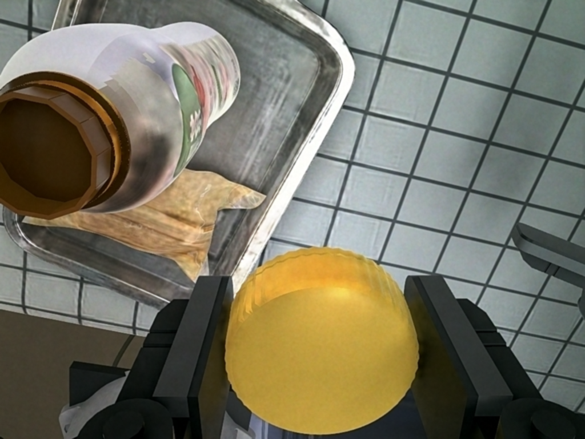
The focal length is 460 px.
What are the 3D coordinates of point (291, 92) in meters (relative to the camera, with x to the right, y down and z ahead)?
(-0.001, -0.089, 0.320)

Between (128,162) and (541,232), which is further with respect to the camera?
(541,232)

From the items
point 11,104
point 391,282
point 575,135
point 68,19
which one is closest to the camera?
point 391,282

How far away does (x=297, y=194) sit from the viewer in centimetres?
35.6

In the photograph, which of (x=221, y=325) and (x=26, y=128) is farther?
(x=26, y=128)

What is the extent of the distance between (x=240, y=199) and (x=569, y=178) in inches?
9.88

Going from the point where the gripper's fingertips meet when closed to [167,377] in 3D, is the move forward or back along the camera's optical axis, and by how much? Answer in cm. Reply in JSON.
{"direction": "back", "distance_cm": 3.0}

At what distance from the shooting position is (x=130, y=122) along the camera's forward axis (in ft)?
0.451

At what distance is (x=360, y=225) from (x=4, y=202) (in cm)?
27.6

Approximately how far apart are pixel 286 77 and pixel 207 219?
11.4 cm

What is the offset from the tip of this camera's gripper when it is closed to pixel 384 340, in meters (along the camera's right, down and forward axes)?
(0.011, 0.000, -0.013)

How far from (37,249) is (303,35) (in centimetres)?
25.5

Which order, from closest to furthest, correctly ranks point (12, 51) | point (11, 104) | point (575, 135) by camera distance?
1. point (11, 104)
2. point (12, 51)
3. point (575, 135)

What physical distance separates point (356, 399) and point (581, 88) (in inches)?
12.83

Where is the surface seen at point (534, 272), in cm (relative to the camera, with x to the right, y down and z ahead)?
(20.2, 4.4, 38.3)

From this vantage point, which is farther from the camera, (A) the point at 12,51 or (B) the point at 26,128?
(A) the point at 12,51

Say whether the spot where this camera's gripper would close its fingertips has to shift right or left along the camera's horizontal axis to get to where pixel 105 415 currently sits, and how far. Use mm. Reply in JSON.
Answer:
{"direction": "left", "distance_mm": 31}

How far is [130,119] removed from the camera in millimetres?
137

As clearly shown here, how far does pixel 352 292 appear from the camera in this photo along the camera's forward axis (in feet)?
0.272

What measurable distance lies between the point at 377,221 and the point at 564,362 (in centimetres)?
23.0

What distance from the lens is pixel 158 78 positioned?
14.5 cm

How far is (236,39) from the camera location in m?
0.307

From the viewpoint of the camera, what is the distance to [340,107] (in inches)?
12.28

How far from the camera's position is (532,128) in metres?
0.335

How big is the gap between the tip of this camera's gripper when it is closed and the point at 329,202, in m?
0.263

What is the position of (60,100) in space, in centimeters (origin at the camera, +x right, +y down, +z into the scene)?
(-5.9, -3.0, 11.6)

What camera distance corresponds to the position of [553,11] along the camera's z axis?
30.4 cm
